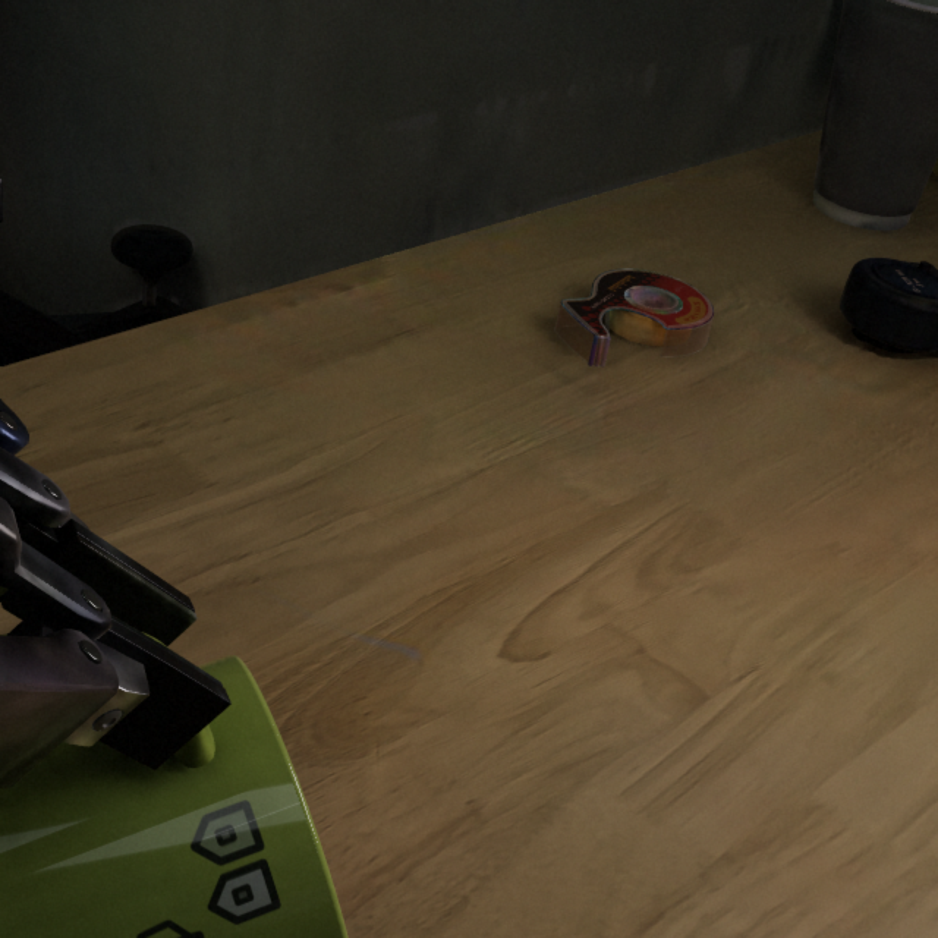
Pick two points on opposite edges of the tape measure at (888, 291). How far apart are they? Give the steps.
Actual size: about 5.1 cm
Edges: (888, 257), (888, 351)
Apparent size = 351 - 257 = 94 px
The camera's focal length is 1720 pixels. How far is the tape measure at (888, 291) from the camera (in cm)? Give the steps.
Depth = focal length * actual size / apparent size = 1720 * 5.1 / 94 = 93.3 cm
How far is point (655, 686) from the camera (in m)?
0.61
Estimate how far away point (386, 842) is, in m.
0.53
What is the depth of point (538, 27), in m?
1.89
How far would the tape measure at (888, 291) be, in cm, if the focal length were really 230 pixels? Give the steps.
Depth = focal length * actual size / apparent size = 230 * 5.1 / 94 = 12.5 cm
